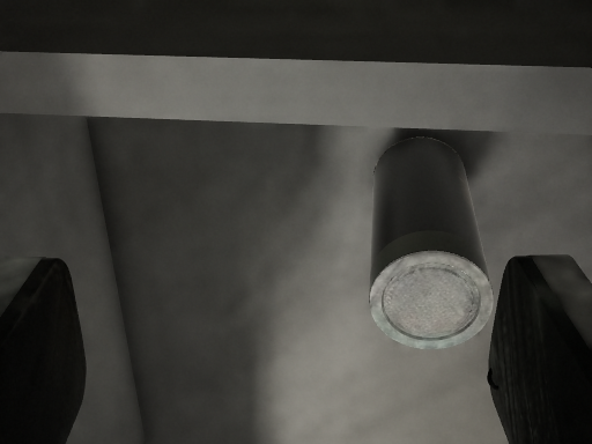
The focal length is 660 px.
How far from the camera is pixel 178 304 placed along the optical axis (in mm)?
351

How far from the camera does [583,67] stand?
0.15 metres

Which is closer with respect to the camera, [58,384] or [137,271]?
[58,384]

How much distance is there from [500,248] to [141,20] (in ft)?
0.65

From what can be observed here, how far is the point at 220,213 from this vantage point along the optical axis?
31.8cm

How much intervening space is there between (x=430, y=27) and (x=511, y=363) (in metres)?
0.12

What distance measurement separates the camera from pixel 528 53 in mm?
156

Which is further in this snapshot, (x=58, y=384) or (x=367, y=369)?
(x=367, y=369)

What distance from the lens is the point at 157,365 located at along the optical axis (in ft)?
1.23

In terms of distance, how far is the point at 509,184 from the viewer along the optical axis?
0.29 m

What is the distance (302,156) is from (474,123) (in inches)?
5.77

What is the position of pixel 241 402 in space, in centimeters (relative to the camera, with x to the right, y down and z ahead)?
(-3.2, 10.5, 38.4)

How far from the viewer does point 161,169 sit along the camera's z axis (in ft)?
1.01

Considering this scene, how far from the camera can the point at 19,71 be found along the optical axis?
16.3 centimetres

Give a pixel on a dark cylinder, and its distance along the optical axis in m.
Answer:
(412, 198), 0.240 m

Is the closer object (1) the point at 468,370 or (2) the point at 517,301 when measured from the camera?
(2) the point at 517,301

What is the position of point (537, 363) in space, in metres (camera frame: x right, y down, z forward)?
(0.025, 0.015, 0.069)

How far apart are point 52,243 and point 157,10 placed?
0.401 ft
